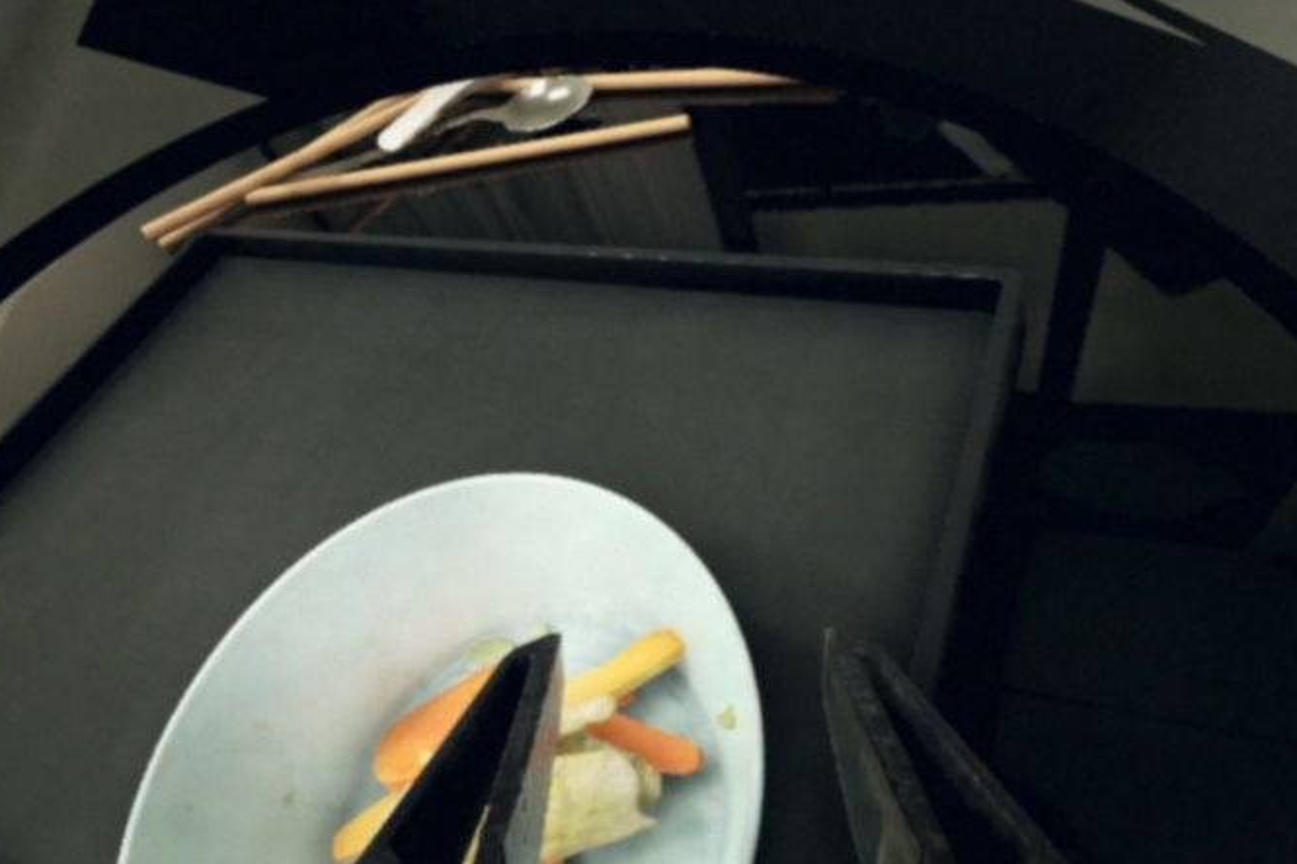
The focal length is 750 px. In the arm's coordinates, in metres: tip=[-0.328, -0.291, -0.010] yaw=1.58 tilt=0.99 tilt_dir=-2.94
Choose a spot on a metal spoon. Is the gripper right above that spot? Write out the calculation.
Metal spoon: pixel (543, 98)
Where the gripper would land: (724, 691)
Error right in the picture ≈ -0.081 m
Error up in the picture ≈ 0.306 m
Picture right, in the arm's axes = (cos(yaw), sin(yaw)) = (cos(1.58), sin(1.58)) = (-0.009, 1.000)
Picture up, in the arm's axes = (-sin(yaw), cos(yaw)) = (-1.000, -0.009)
Move = error right · picture right + error up · picture up = -0.081 · (-0.009, 1.000) + 0.306 · (-1.000, -0.009) = (-0.305, -0.084) m
Goal = tip + move = (-0.328, -0.291) + (-0.305, -0.084) = (-0.633, -0.375) m
Length of the move = √((-0.305)² + (-0.084)²) = 0.316 m
Lined up (within 0.02 m)? 0.316 ≥ 0.02, so no
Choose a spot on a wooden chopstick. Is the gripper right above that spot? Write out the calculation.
Wooden chopstick: pixel (652, 127)
Where the gripper would land: (724, 691)
Error right in the picture ≈ -0.026 m
Error up in the picture ≈ 0.254 m
Picture right, in the arm's axes = (cos(yaw), sin(yaw)) = (cos(1.58), sin(1.58)) = (-0.009, 1.000)
Picture up, in the arm's axes = (-sin(yaw), cos(yaw)) = (-1.000, -0.009)
Move = error right · picture right + error up · picture up = -0.026 · (-0.009, 1.000) + 0.254 · (-1.000, -0.009) = (-0.254, -0.028) m
Goal = tip + move = (-0.328, -0.291) + (-0.254, -0.028) = (-0.582, -0.319) m
Length of the move = √((-0.254)² + (-0.028)²) = 0.256 m
Lined up (within 0.02 m)? 0.256 ≥ 0.02, so no
